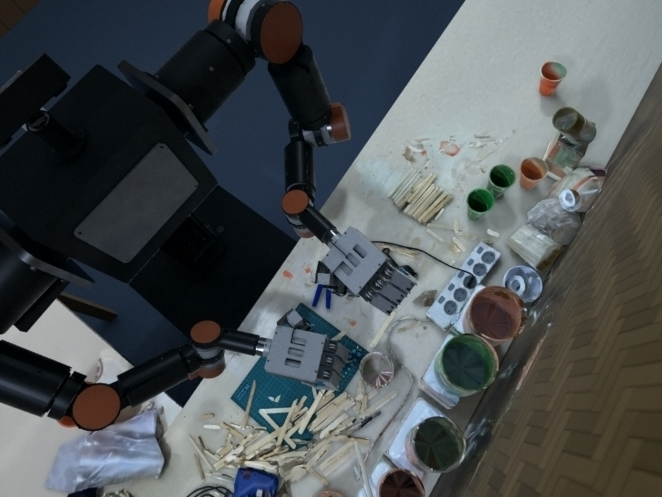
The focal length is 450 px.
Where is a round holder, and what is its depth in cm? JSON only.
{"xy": [374, 362], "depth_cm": 112.1}
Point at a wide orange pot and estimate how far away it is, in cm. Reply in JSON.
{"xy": [491, 316], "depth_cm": 94.8}
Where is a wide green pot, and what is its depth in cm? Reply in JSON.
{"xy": [455, 369], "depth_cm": 91.3}
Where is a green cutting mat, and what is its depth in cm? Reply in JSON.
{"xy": [269, 386], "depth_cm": 113.5}
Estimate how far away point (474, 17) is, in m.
1.456
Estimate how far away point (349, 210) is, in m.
1.277
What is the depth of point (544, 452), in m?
0.514
